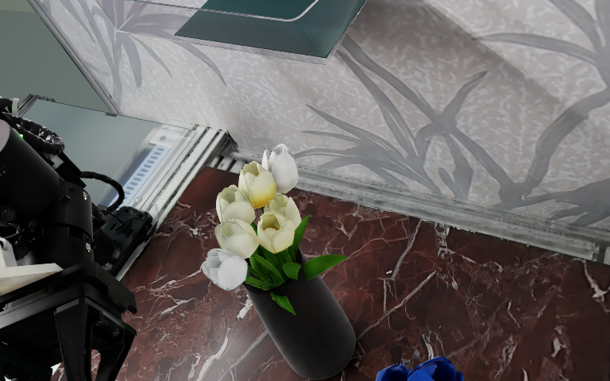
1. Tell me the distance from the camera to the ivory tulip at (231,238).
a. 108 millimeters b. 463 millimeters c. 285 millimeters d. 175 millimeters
b
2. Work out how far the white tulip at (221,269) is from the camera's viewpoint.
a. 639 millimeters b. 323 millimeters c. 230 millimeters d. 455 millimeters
d
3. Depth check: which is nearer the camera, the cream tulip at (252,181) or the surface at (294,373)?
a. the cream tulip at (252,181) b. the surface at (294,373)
a
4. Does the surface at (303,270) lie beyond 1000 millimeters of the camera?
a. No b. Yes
a
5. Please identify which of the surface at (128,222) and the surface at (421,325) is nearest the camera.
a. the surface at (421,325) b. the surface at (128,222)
a
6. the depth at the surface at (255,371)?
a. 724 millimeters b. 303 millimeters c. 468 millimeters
a
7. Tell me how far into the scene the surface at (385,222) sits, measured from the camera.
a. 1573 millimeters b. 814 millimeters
b
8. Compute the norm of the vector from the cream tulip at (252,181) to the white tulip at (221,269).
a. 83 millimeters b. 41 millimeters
a
